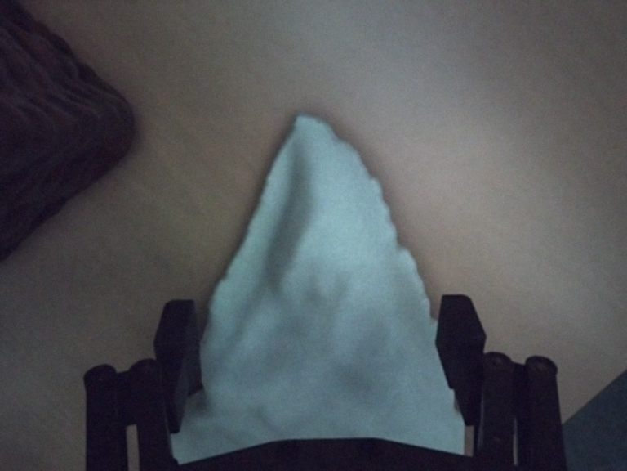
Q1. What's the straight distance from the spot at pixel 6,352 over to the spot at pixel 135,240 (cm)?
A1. Approximately 6.3 cm.

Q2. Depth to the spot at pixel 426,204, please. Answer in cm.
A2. About 20.2 cm.

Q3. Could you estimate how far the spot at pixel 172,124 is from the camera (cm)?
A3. Looks like 19.5 cm.

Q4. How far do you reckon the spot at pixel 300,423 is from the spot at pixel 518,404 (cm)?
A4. ~7.3 cm

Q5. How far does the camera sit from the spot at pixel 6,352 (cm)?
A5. Its depth is about 20.8 cm.

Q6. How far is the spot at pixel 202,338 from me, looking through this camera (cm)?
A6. Somewhere near 20.4 cm.

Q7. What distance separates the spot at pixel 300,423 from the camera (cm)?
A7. Roughly 18.6 cm from the viewpoint.

